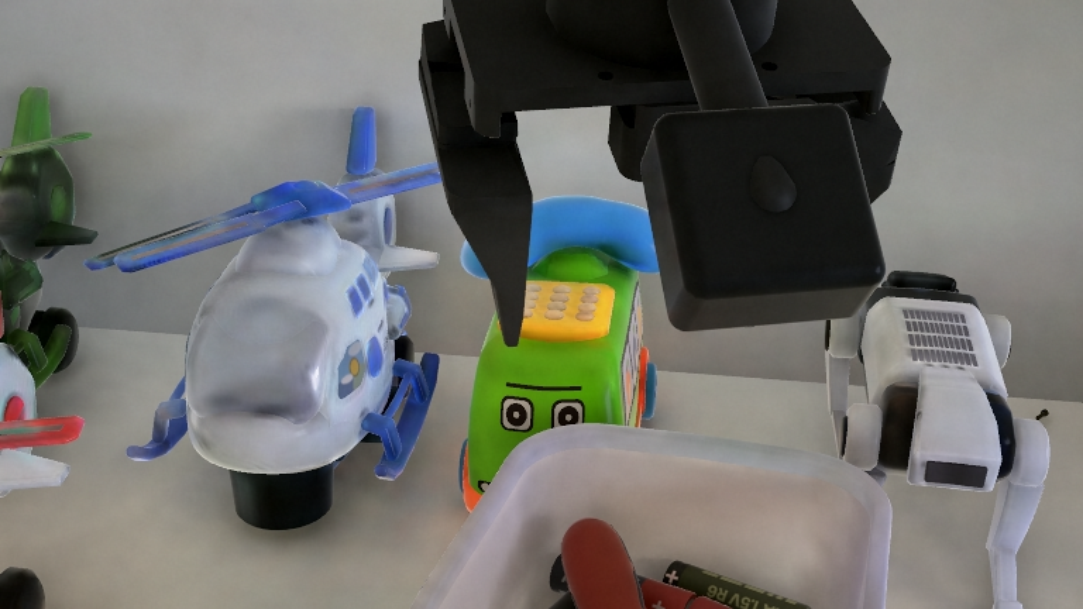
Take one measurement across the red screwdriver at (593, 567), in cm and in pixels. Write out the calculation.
Real span ≈ 2.1 cm
Edge pixels: (565, 575), (630, 558)
Span in the image = √((630 − 565)² + (575 − 558)²) = 67 px
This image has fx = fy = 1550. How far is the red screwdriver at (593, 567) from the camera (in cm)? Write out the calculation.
Distance from the camera = focal length × real span / span in the image = 1550 × 2.1 / 67 = 48.6 cm
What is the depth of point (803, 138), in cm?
31.7
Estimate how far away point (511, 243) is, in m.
0.39
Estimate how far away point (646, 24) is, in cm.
35.9
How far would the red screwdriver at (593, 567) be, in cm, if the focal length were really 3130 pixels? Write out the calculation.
Distance from the camera = focal length × real span / span in the image = 3130 × 2.1 / 67 = 98.1 cm
